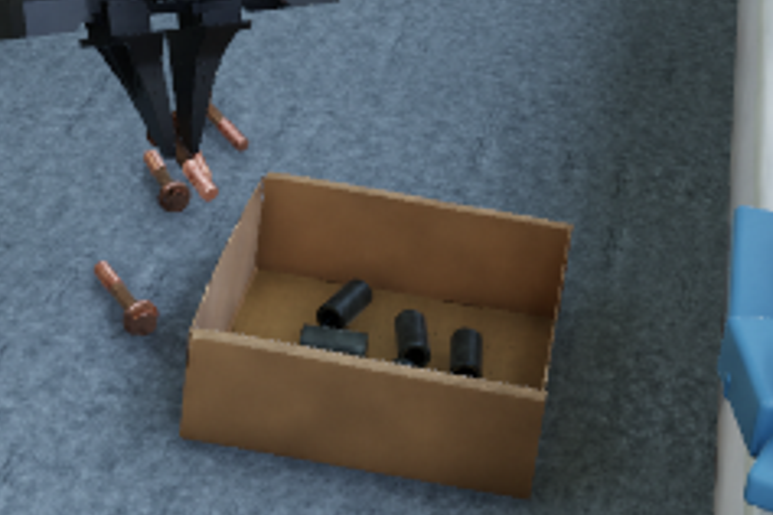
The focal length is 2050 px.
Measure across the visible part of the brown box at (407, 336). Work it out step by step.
Actual span ≈ 20.2 cm
Edge pixels: (202, 300), (549, 361)
Span in pixels = √((549 − 202)² + (361 − 300)²) = 352 px
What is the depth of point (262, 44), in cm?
149.9
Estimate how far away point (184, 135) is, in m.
1.11
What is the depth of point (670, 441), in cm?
109.0
